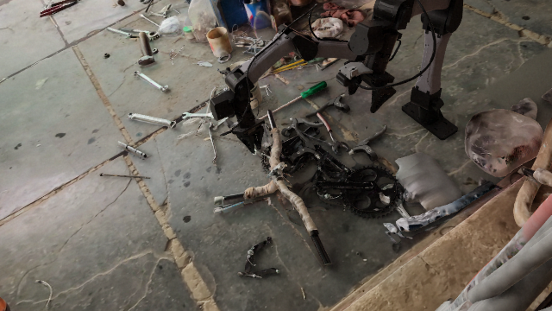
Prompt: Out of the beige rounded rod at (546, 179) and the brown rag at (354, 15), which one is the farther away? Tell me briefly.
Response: The brown rag lies farther out.

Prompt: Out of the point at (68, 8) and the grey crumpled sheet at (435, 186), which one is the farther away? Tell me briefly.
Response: The point at (68, 8) lies farther out.

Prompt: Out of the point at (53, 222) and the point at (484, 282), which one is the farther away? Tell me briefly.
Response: The point at (53, 222) lies farther out.

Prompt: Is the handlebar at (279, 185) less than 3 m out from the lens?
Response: Yes

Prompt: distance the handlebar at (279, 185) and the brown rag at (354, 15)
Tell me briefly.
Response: approx 0.96 m

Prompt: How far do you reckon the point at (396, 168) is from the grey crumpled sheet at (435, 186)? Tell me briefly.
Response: I'd say 0.14 m.

